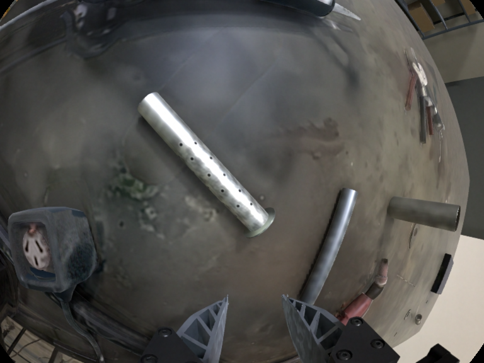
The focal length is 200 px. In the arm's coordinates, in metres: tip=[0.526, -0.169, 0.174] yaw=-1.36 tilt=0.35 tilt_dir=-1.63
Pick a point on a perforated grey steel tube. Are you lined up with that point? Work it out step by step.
Perforated grey steel tube: pixel (162, 126)
Going straight down, the gripper lands at: (225, 249)
Gap right in the picture ≈ -0.057 m
Gap up in the picture ≈ 0.116 m
Picture right, in the arm's axes = (cos(yaw), sin(yaw)) = (cos(-1.36), sin(-1.36)) = (0.209, -0.978)
Picture up, in the arm's axes = (-sin(yaw), cos(yaw)) = (0.978, 0.209)
Move = gap right * picture right + gap up * picture up = -0.057 * (0.209, -0.978) + 0.116 * (0.978, 0.209) = (0.102, 0.080) m
Goal = tip + move = (0.526, -0.169) + (0.102, 0.080) = (0.628, -0.089) m
Distance to move = sqrt(0.102^2 + 0.080^2) = 0.130 m
Lined up (within 0.02 m)? 0.130 >= 0.02, so no
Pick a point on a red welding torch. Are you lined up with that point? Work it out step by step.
Red welding torch: pixel (380, 282)
Going straight down, the gripper lands at: (225, 249)
Gap right in the picture ≈ 0.260 m
Gap up in the picture ≈ -0.110 m
Picture right, in the arm's axes = (cos(yaw), sin(yaw)) = (cos(-1.36), sin(-1.36)) = (0.209, -0.978)
Picture up, in the arm's axes = (-sin(yaw), cos(yaw)) = (0.978, 0.209)
Move = gap right * picture right + gap up * picture up = 0.260 * (0.209, -0.978) + (-0.110) * (0.978, 0.209) = (-0.053, -0.277) m
Goal = tip + move = (0.526, -0.169) + (-0.053, -0.277) = (0.473, -0.446) m
Distance to move = sqrt((-0.053)^2 + (-0.277)^2) = 0.282 m
Lined up (within 0.02 m)? 0.282 >= 0.02, so no
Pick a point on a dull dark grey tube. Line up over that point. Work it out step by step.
Dull dark grey tube: pixel (409, 212)
Going straight down, the gripper lands at: (225, 249)
Gap right in the picture ≈ 0.289 m
Gap up in the picture ≈ 0.016 m
Picture right, in the arm's axes = (cos(yaw), sin(yaw)) = (cos(-1.36), sin(-1.36)) = (0.209, -0.978)
Picture up, in the arm's axes = (-sin(yaw), cos(yaw)) = (0.978, 0.209)
Move = gap right * picture right + gap up * picture up = 0.289 * (0.209, -0.978) + 0.016 * (0.978, 0.209) = (0.076, -0.279) m
Goal = tip + move = (0.526, -0.169) + (0.076, -0.279) = (0.602, -0.448) m
Distance to move = sqrt(0.076^2 + (-0.279)^2) = 0.289 m
Already lined up (within 0.02 m)? 0.289 >= 0.02, so no
